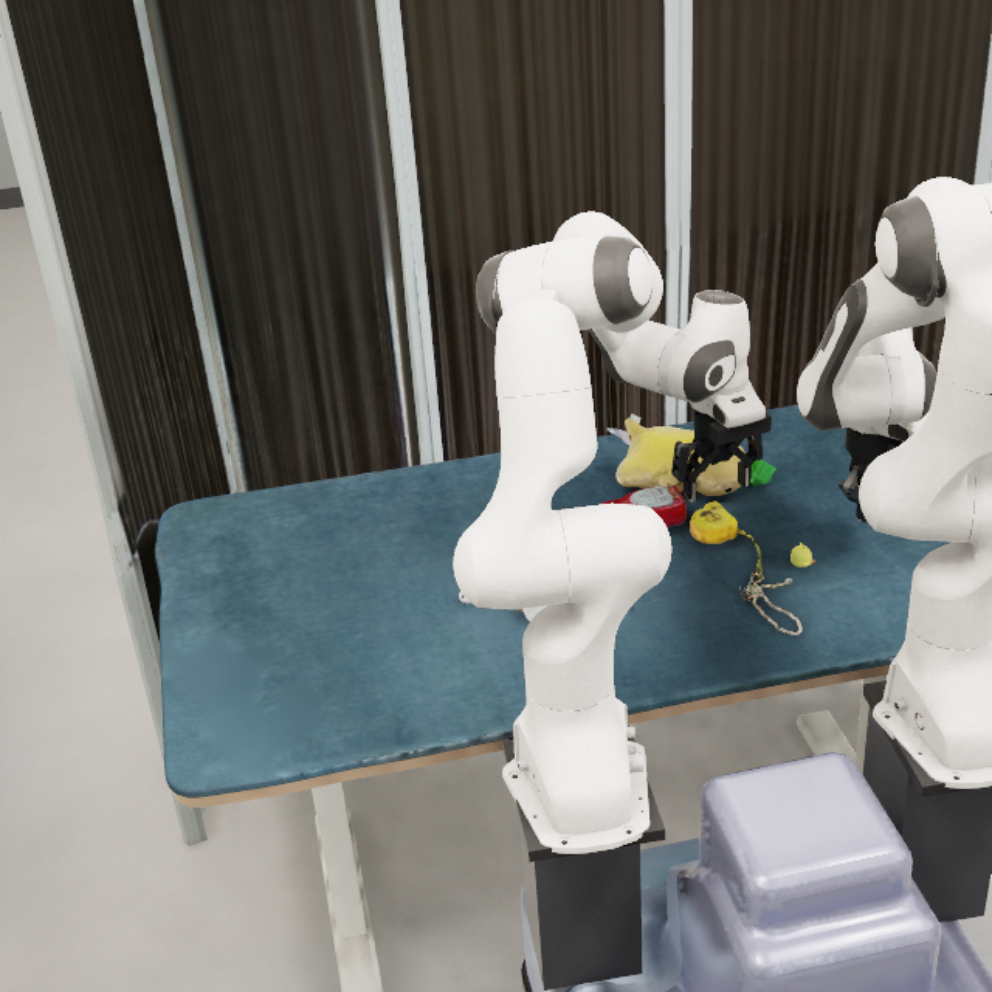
the yellow tape measure at 713,520 est. width (meters): 0.07
